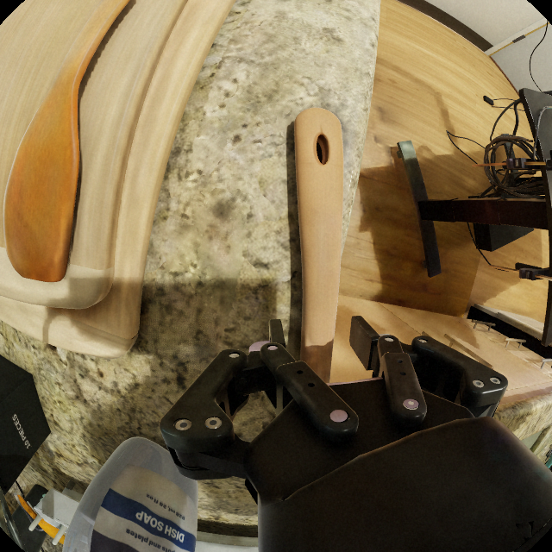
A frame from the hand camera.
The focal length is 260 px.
Q1. From the camera, how far is the spot at <447, 249> (inches)? Leave out the unit.
A1. 41.7

Q2. the depth at the drawer seen at <538, 360> (inches)? Leave out the unit.
A2. 21.7

Q3. Can you tell how far the spot at <114, 179> is from the camera (inches)? Leave out the unit.
A3. 4.7

Q4. I'd like to know which is nearer the camera: the spot at <404, 336> or the spot at <375, 243>.
A4. spot at <404, 336>

